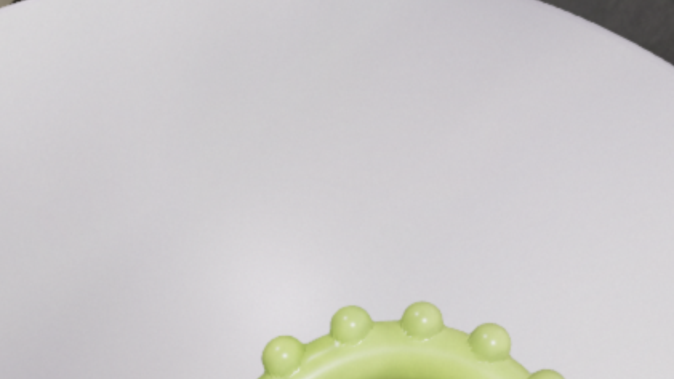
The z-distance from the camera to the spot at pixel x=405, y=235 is 35.5 cm.
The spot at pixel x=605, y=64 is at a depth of 39.7 cm.
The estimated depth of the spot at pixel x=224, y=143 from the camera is 42.3 cm.
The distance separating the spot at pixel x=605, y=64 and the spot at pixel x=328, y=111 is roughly 20.4 cm.
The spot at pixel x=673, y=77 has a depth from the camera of 38.0 cm.
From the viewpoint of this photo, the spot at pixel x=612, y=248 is 32.1 cm away.
